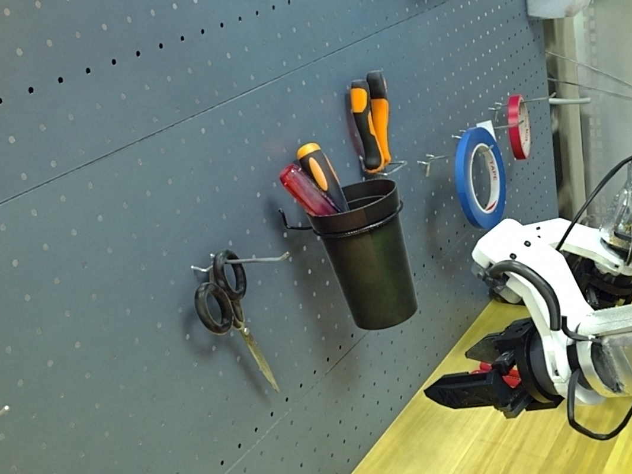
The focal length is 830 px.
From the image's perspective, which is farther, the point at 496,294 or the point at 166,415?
the point at 496,294

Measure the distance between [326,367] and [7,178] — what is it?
41.8 cm

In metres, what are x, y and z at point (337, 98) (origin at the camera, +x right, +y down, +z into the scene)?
(0.021, -0.139, 0.833)

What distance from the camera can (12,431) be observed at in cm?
53.7

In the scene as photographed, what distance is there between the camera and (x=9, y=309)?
530 millimetres

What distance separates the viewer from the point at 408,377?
3.269ft

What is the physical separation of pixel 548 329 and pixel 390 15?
0.467 m

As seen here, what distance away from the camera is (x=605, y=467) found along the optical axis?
833mm

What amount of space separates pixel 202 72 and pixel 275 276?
0.662 feet

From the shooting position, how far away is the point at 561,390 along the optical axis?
0.571 metres

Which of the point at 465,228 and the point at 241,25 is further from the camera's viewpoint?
the point at 465,228

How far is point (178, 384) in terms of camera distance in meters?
0.664

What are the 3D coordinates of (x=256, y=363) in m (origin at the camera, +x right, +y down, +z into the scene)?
(-0.054, 0.114, 0.746)

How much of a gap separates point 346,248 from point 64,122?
0.271 m

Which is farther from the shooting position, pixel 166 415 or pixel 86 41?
pixel 166 415

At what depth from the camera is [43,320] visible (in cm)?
55.2

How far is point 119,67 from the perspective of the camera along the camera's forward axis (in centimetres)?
59.4
